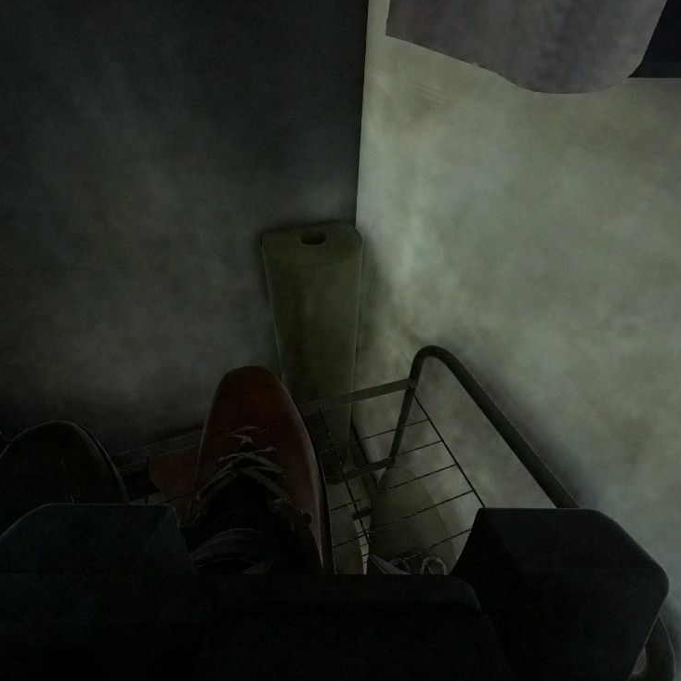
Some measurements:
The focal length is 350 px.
Depth of the shoe rack at pixel 531,463 from the viewer? Give it in inches. Just the number.
=> 9.9
Could you estimate how much farther the rolled mat at pixel 326,354 is from the camera than the point at 556,503? Give it in inches. Just the number.
=> 12.2
Find which of the point at 193,416 and the point at 619,283 lies farther from the camera.
=> point at 193,416
What distance separates the shoe rack at pixel 531,463 from the rolled mat at pixel 326,354? Give it in inches. Just the number.
=> 13.5
checking depth order, the point at 177,323 or the point at 297,10 nearer the camera?
=> point at 297,10
